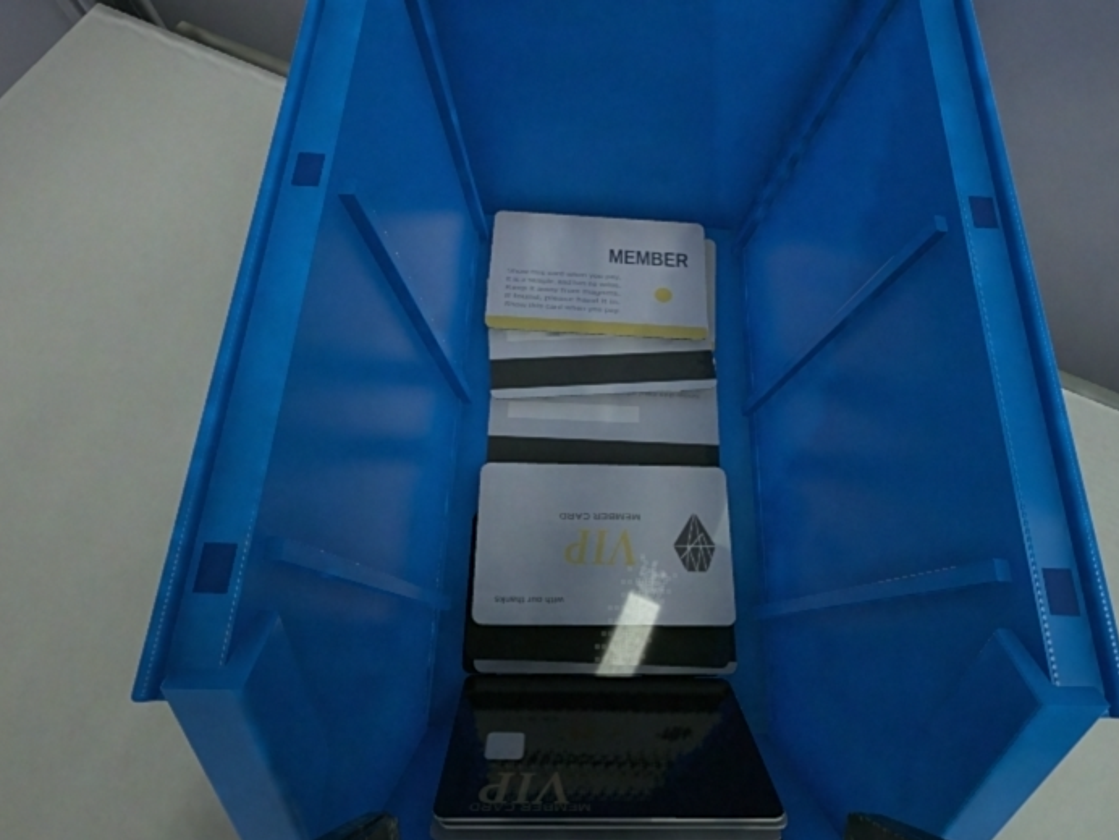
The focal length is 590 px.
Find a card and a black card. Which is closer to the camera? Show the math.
Card: pixel (623, 539), depth ≈ 20.0 cm
Black card: pixel (521, 730), depth ≈ 16.7 cm
Comparison: 16.7 < 20.0
Answer: black card
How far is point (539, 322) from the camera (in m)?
0.226
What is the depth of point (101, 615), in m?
0.196
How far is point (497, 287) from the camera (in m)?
0.230
